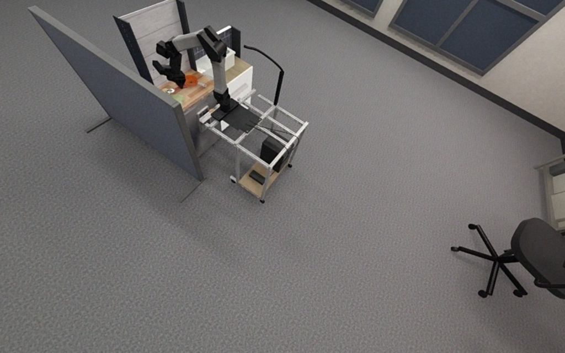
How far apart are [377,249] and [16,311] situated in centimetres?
237.5

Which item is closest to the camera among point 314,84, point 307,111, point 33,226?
point 33,226

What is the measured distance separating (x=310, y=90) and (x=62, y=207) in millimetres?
2494

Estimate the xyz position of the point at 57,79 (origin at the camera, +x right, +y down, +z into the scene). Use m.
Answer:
(-2.075, -0.894, 1.916)

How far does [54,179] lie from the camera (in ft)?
4.995

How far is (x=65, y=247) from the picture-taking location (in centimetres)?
134.8

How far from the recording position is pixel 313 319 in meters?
1.422

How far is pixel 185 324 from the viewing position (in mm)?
1284

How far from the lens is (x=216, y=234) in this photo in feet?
5.107

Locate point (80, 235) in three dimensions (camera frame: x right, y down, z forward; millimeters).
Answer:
(-1358, 395, 1394)

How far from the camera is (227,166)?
183.4 cm

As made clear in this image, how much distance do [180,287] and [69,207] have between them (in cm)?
97.7

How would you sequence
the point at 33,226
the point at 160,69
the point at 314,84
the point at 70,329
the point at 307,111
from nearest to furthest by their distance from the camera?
the point at 160,69 < the point at 70,329 < the point at 33,226 < the point at 307,111 < the point at 314,84

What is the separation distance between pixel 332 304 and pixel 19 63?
3.448 metres

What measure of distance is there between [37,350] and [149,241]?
705 millimetres

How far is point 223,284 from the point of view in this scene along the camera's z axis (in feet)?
4.655

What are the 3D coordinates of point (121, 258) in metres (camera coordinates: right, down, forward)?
(-1.068, 0.544, 1.378)

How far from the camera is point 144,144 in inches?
70.10

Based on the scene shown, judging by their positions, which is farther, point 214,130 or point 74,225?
point 74,225

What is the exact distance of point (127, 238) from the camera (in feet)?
4.713

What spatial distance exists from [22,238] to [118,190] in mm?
568

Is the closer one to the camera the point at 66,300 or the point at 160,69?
the point at 160,69

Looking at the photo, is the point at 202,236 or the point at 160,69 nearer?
the point at 160,69
